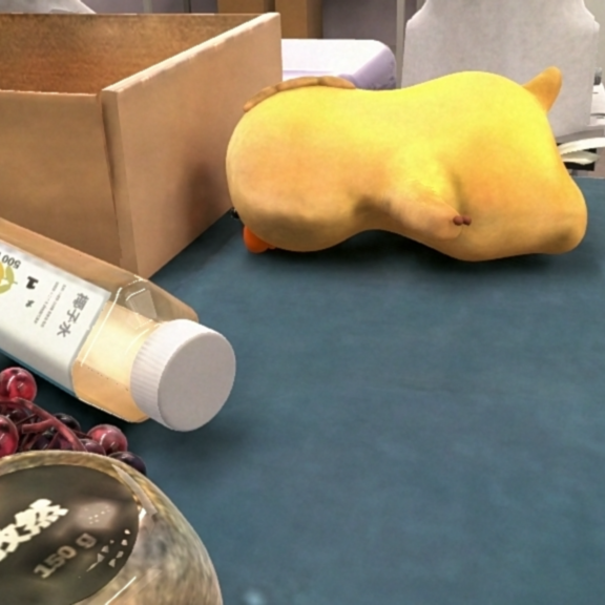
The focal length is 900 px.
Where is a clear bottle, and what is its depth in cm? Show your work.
Pixel: (46, 331)
Endpoints: (14, 360), (72, 248)
Apparent size = sqrt((72 - 14)^2 + (360 - 248)^2) = 126 px
Physical size: about 5.6 cm
Distance = focal length * physical size / apparent size = 900 * 5.6 / 126 = 40.0 cm
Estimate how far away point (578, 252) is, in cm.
53.1
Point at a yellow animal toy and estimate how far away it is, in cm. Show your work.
Pixel: (463, 132)
Endpoints: (226, 174), (596, 160)
Apparent size = sqrt((596 - 226)^2 + (174 - 160)^2) = 370 px
Physical size: about 21.1 cm
Distance = focal length * physical size / apparent size = 900 * 21.1 / 370 = 51.3 cm
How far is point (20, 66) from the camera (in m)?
0.784
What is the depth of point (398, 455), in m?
0.363
